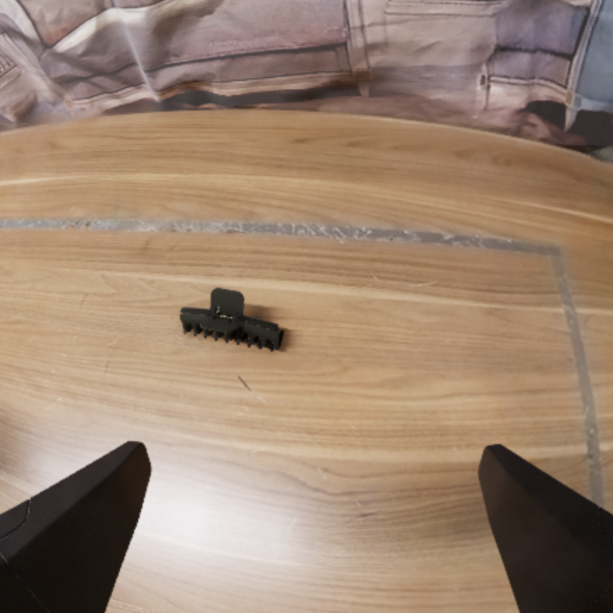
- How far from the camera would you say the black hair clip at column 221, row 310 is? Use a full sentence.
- Seen from the camera, the black hair clip at column 221, row 310 lies at a depth of 37.3 cm.
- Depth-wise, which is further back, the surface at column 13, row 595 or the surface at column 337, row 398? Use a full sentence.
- In this photo, of the surface at column 13, row 595 and the surface at column 337, row 398, the more distant one is the surface at column 337, row 398.
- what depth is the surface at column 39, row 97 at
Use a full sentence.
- The distance between the lens and the surface at column 39, row 97 is 60.4 cm.
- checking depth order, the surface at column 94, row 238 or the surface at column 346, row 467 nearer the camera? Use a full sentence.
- Between the surface at column 346, row 467 and the surface at column 94, row 238, the nearer to the camera turns out to be the surface at column 346, row 467.
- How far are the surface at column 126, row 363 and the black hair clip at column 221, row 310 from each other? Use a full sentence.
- The direct distance between the surface at column 126, row 363 and the black hair clip at column 221, row 310 works out to 12.9 cm.
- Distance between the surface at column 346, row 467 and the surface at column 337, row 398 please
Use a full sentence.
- The real-world distance between the surface at column 346, row 467 and the surface at column 337, row 398 is approximately 6.8 cm.
